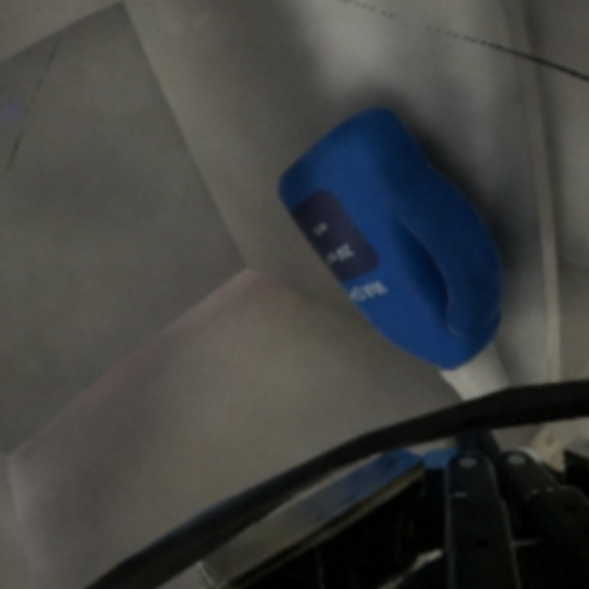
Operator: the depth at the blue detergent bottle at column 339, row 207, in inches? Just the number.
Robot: 6.9
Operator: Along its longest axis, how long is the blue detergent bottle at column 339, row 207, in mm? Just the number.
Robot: 96
